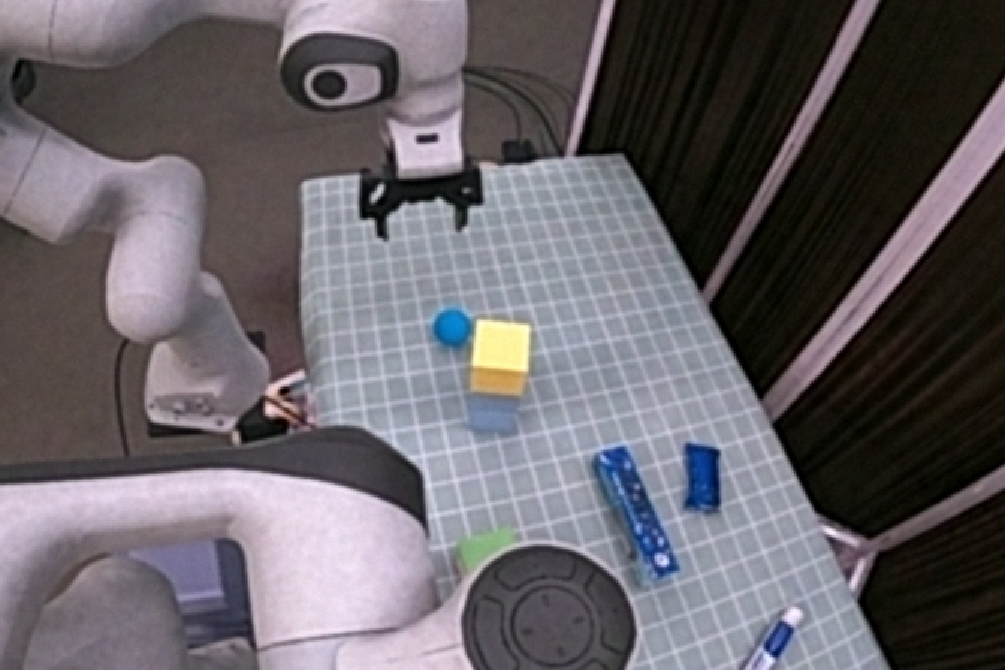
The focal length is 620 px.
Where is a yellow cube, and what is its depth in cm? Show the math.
Pixel: (497, 338)
Edge pixels: (497, 393), (504, 323)
Size in the image = sqrt((504 - 497)^2 + (393 - 323)^2) = 70 px
Actual size: about 9.5 cm
Depth = focal length * actual size / size in the image = 620 * 9.5 / 70 = 84.1 cm
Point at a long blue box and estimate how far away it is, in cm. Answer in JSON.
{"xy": [631, 504], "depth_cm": 84.9}
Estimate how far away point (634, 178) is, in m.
1.35
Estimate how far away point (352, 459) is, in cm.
26.6
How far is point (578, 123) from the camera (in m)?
1.34
